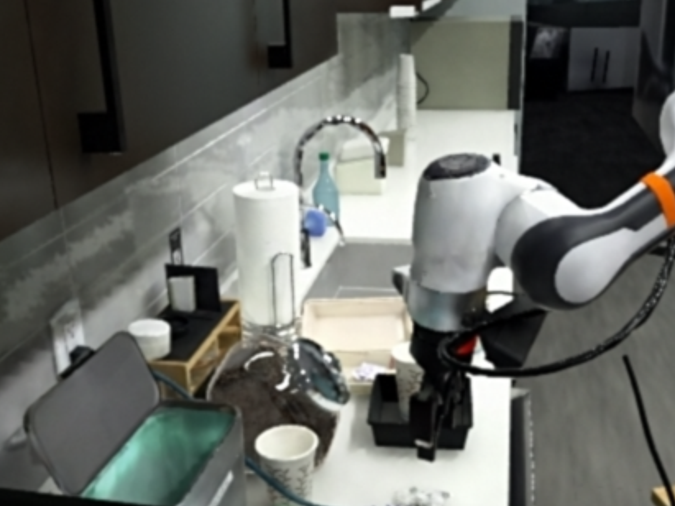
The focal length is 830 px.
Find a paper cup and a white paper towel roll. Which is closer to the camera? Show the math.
Paper cup: pixel (281, 447), depth ~ 122.1 cm
White paper towel roll: pixel (263, 304), depth ~ 170.7 cm
Compare the depths: 122.1 < 170.7
Answer: paper cup
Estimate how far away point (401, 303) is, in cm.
176.8
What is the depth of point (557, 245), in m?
0.79
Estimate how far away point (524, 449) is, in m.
1.43
